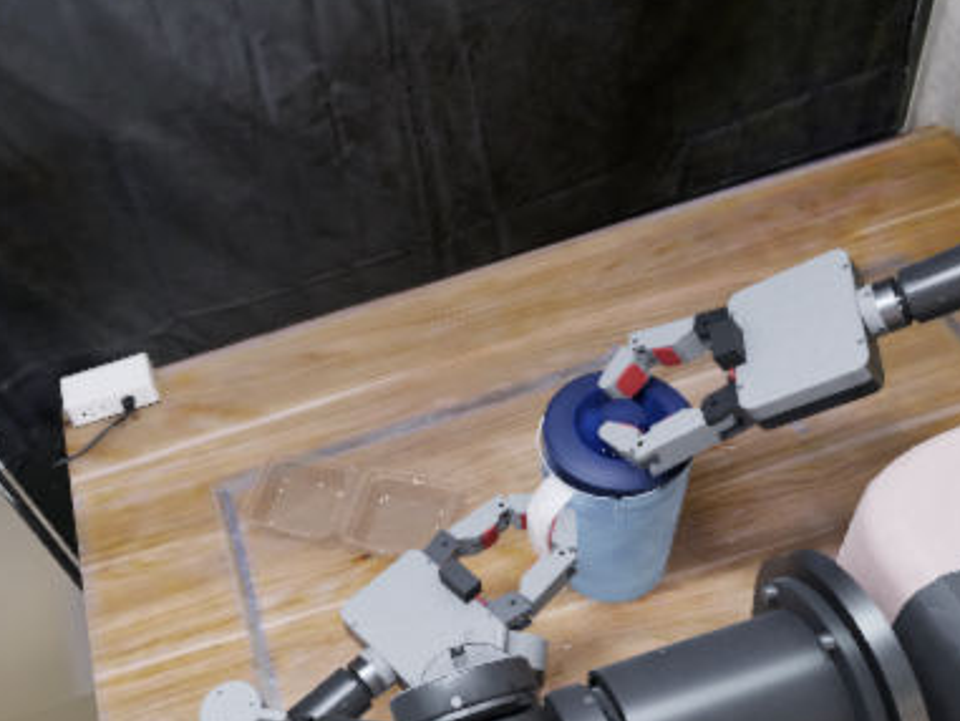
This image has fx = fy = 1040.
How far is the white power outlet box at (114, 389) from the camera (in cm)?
156.5
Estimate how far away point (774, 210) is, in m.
1.620
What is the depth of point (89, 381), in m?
1.602
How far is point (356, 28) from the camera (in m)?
1.320
